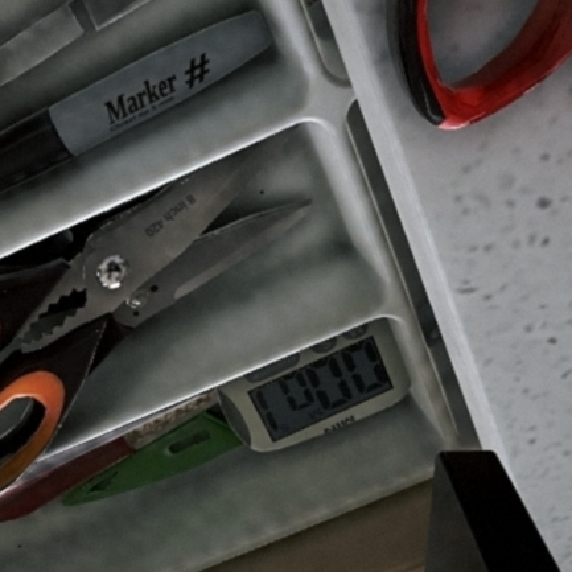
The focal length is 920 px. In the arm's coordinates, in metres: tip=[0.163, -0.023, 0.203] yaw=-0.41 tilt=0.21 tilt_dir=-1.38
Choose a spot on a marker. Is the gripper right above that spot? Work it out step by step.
Marker: pixel (177, 73)
Going straight down, the gripper lands at: (126, 20)
Offset right in the picture ≈ 0.018 m
Offset up in the picture ≈ -0.015 m
Picture right, in the arm's axes = (cos(yaw), sin(yaw)) = (cos(-0.41), sin(-0.41)) = (0.917, -0.399)
Picture up, in the arm's axes = (-sin(yaw), cos(yaw)) = (0.399, 0.917)
Move = offset right · picture right + offset up · picture up = 0.018 · (0.917, -0.399) + (-0.015) · (0.399, 0.917) = (0.011, -0.021) m
Target = tip + move = (0.163, -0.023) + (0.011, -0.021) = (0.174, -0.044) m
Distance to move = √(0.011² + (-0.021)²) = 0.024 m
Lined up (within 0.02 m)? 0.024 ≥ 0.02, so no
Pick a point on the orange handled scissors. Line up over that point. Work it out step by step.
Orange handled scissors: pixel (66, 361)
Going straight down, the gripper lands at: (126, 20)
Offset right in the picture ≈ -0.032 m
Offset up in the picture ≈ -0.122 m
Picture right, in the arm's axes = (cos(yaw), sin(yaw)) = (cos(-0.41), sin(-0.41)) = (0.917, -0.399)
Picture up, in the arm's axes = (-sin(yaw), cos(yaw)) = (0.399, 0.917)
Move = offset right · picture right + offset up · picture up = -0.032 · (0.917, -0.399) + (-0.122) · (0.399, 0.917) = (-0.078, -0.099) m
Target = tip + move = (0.163, -0.023) + (-0.078, -0.099) = (0.085, -0.122) m
Distance to move = √((-0.078)² + (-0.099)²) = 0.126 m
Lined up already (within 0.02 m)? 0.126 ≥ 0.02, so no
